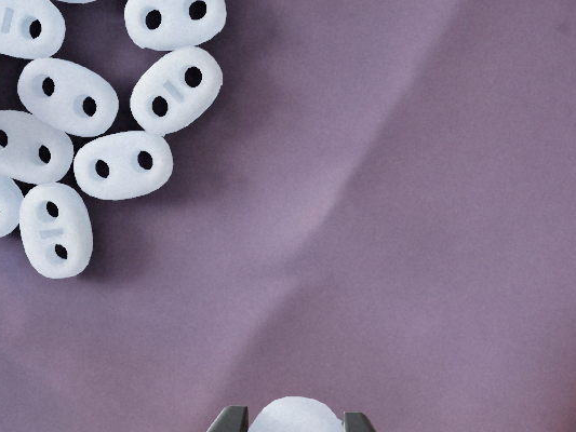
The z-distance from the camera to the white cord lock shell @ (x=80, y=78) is 171 mm.
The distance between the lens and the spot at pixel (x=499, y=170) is 180 mm.
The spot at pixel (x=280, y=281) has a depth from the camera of 186 mm.
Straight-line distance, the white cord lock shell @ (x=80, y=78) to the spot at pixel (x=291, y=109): 48 mm.
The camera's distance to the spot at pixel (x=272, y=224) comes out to 183 mm.
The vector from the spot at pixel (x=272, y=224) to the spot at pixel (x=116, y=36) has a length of 57 mm.
